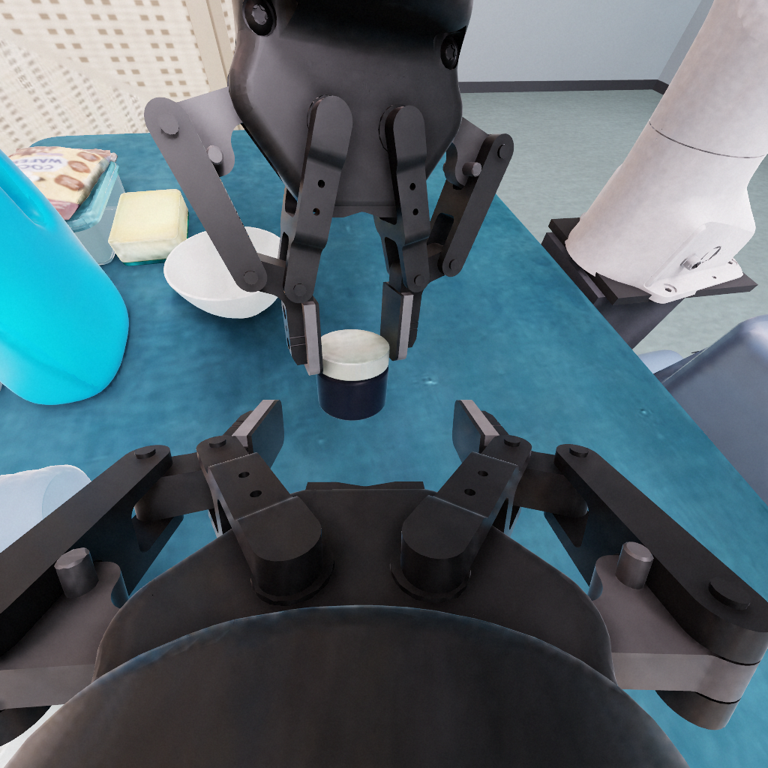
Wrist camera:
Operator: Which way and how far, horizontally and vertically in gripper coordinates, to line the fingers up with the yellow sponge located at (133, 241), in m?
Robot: It's 0.261 meters left and 0.096 meters up in the gripper's frame.
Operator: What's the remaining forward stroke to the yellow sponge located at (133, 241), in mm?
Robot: About 266 millimeters, forward only.
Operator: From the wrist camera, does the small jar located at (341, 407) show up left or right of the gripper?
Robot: Left, that's it.
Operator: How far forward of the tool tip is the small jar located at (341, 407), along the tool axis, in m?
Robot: Close to 0.023 meters.
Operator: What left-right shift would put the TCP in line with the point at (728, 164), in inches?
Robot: 13.2 inches right or so.
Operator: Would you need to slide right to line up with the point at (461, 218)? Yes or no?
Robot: Yes
